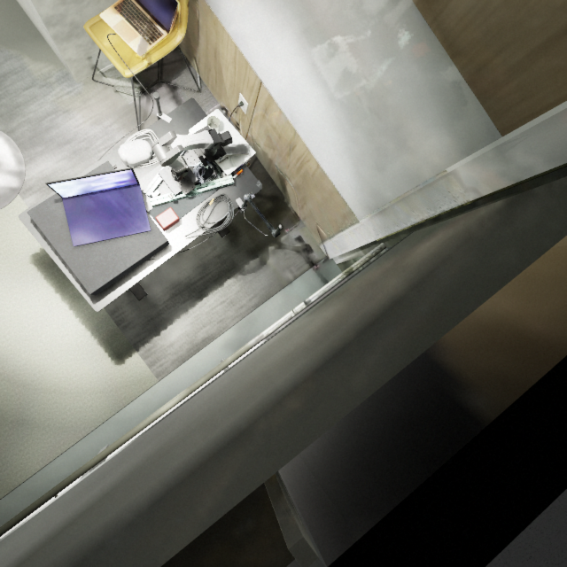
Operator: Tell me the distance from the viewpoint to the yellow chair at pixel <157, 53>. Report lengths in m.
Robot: I'd say 2.47 metres.
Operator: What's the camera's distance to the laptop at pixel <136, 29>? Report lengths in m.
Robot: Approximately 2.47 metres.
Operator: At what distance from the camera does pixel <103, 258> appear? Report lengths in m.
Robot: Approximately 2.12 metres.
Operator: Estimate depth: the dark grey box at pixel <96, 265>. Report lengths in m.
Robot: That's 2.12 metres.
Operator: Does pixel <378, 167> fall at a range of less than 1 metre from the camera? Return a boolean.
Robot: false
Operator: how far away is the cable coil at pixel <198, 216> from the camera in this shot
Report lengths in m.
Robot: That's 2.33 metres.
